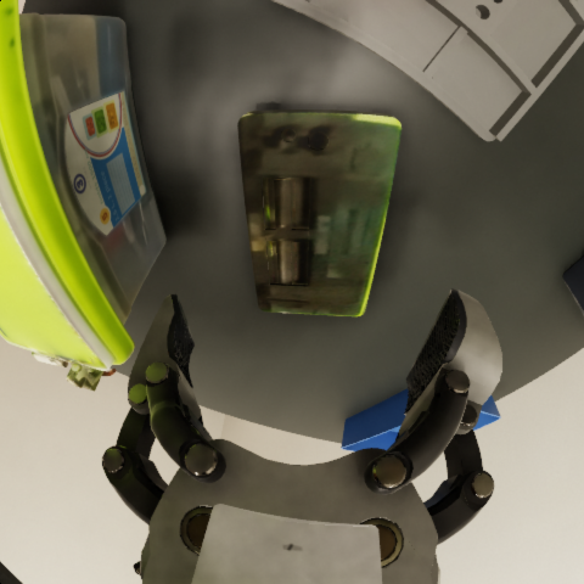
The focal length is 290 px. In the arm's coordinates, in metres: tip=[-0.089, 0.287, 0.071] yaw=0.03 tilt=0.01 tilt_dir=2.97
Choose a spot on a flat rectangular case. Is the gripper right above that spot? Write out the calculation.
Flat rectangular case: pixel (298, 219)
Going straight down, the gripper lands at: (313, 232)
Gap right in the picture ≈ -0.009 m
Gap up in the picture ≈ 0.007 m
Picture right, in the arm's axes = (cos(yaw), sin(yaw)) = (cos(0.03), sin(0.03)) = (1.000, 0.030)
Picture up, in the arm's axes = (-sin(yaw), cos(yaw)) = (-0.030, 1.000)
Move = gap right · picture right + gap up · picture up = -0.009 · (1.000, 0.030) + 0.007 · (-0.030, 1.000) = (-0.009, 0.007) m
New position = tip + move = (-0.089, 0.287) + (-0.009, 0.007) = (-0.098, 0.294) m
Distance to move = √((-0.009)² + 0.007²) = 0.011 m
Lined up (within 0.02 m)? 0.011 < 0.02, so yes
